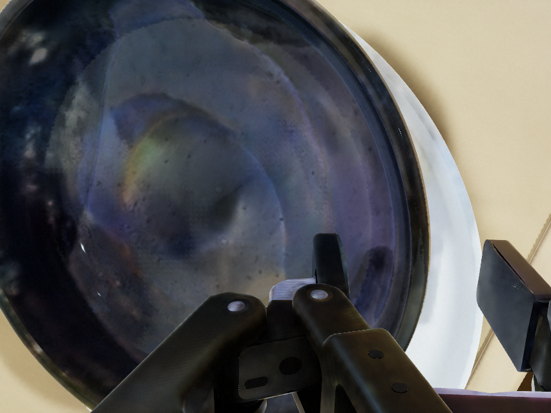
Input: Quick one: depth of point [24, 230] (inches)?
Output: 9.6
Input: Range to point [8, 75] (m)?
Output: 0.209
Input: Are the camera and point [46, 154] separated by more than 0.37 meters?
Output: No
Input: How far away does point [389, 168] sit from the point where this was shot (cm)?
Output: 16.1
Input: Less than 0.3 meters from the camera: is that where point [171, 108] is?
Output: Yes
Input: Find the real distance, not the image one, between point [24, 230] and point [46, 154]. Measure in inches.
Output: 1.4
